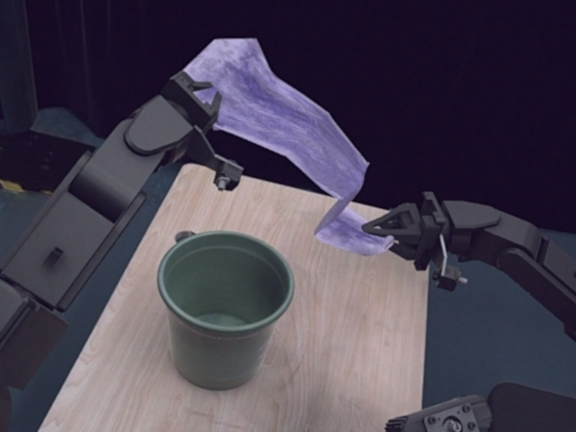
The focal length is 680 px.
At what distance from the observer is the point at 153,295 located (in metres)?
1.291

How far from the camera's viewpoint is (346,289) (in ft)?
4.510

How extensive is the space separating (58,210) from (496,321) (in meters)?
1.862

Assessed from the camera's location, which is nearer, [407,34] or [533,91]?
[407,34]

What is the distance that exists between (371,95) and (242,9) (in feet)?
1.692

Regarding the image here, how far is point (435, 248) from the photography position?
952 millimetres

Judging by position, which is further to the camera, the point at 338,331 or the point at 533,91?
the point at 533,91

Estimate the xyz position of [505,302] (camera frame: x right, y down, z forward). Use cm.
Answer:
(74.6, 29.7, 231.1)

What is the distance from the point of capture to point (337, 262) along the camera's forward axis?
143.1 centimetres

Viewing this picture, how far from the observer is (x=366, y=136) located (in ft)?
7.858

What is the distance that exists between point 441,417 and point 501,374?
1.601 metres

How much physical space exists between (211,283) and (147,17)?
1329 mm

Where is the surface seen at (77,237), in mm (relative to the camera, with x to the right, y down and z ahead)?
(-206, 21, 662)

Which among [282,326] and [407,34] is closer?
[282,326]

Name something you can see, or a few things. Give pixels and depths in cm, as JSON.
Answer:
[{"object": "green plastic container", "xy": [205, 291], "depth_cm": 122.8}, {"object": "thin purple sheet", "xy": [271, 124], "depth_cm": 84.7}]

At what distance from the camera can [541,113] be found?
2271mm

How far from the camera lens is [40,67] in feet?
8.543

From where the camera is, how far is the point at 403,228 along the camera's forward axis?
3.147 ft
